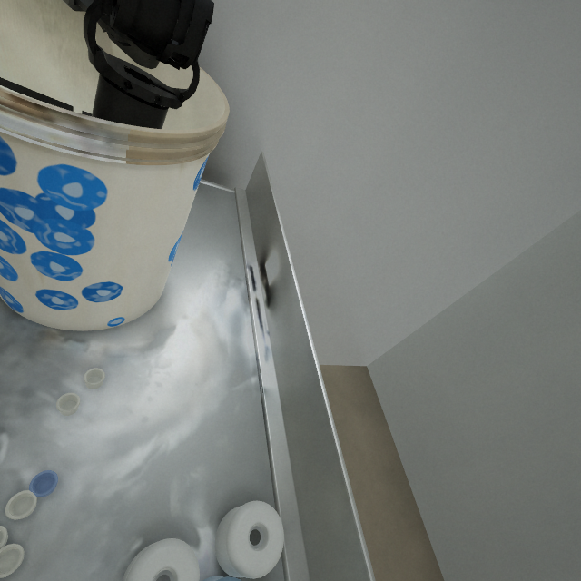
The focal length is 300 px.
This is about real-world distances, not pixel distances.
As the crow flies, the point at (17, 7) to the point at (173, 200) is 8.7 in.
The real-world distance between the point at (110, 291) and the point at (16, 124) is approximately 7.1 in.
The z-distance from the camera to the point at (205, 4) is 9.1 in.
Measured from the camera, the farther of the point at (241, 536) and the point at (110, 291) is the point at (110, 291).
